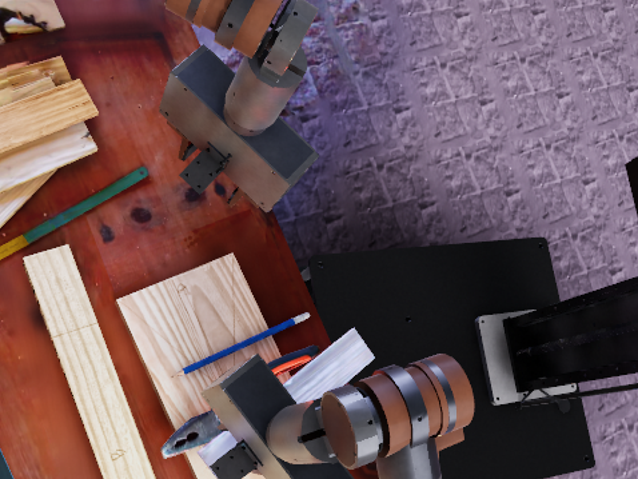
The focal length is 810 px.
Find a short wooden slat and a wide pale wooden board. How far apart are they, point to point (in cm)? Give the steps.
Short wooden slat: pixel (64, 103), depth ≈ 89.7 cm
Wide pale wooden board: pixel (224, 312), depth ≈ 91.3 cm
Offset across the image ≈ 29.3 cm
Depth offset = 91.3 - 89.7 = 1.6 cm
Straight-line distance = √(offset across the image² + depth offset²) = √(29.3² + 1.6²) = 29.3 cm
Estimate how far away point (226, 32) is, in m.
0.57
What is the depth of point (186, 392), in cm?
87.6
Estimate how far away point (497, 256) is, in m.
1.61
